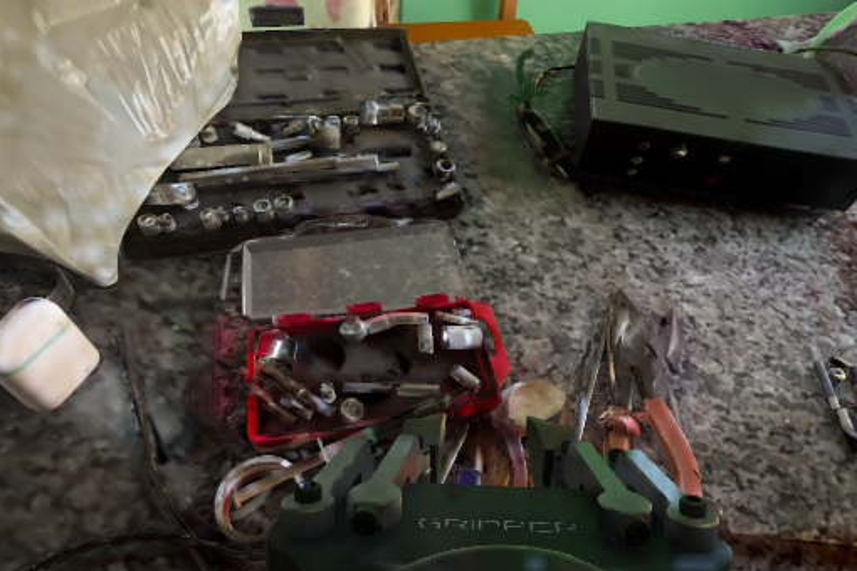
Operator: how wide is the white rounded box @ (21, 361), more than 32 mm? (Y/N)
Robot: Y
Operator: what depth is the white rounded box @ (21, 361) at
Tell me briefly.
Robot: About 324 mm.
